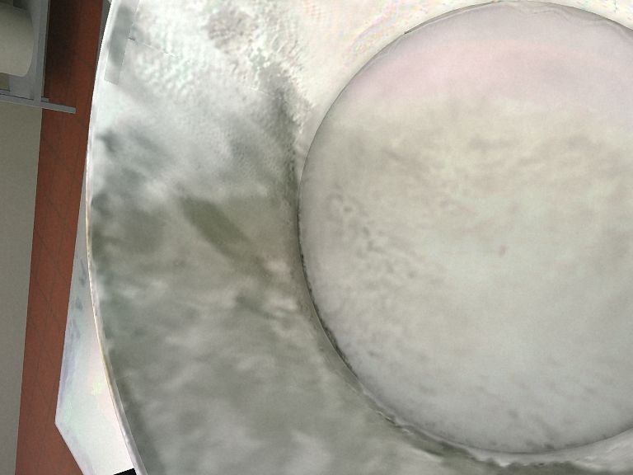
- How far does the surface at (316, 215) lie from the point of view of this shot? Use inches. Tell me briefly.
- About 7.5 in.
- Work out how far the surface at (586, 56) is from the surface at (456, 432). Use inches. Tell me briefly.
- 4.9 in or so.
- The surface at (456, 432) — depth? Use inches. Tell me briefly.
- Maybe 5.9 in.
